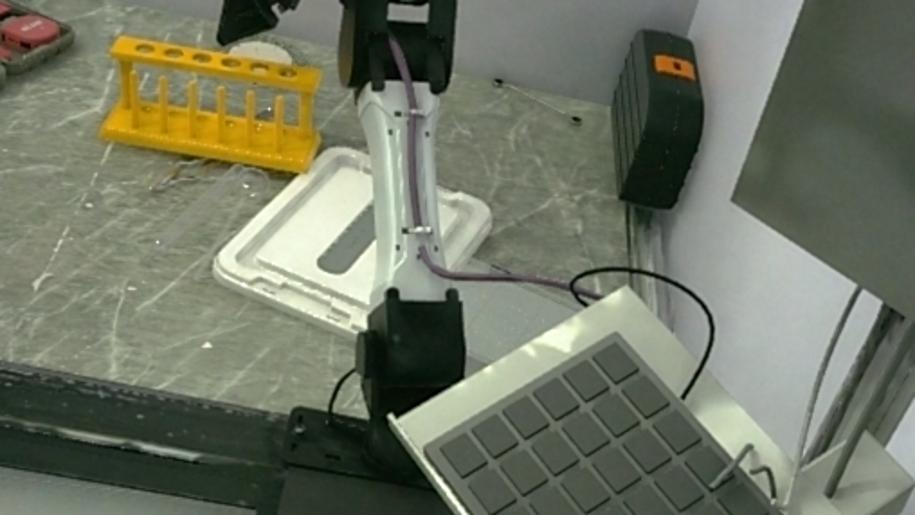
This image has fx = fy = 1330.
To grasp the yellow test tube rack, what opening width is needed?
A. 0.06 meters B. 0.08 meters C. 0.12 meters D. 0.16 meters
Answer: C
How long is the yellow test tube rack in reality?
A. 0.49 meters B. 0.33 meters C. 0.22 meters
Answer: C
Looking at this photo, what's the depth of the red tape measure at 15,31?
A. 1.57 meters B. 0.76 meters
Answer: A
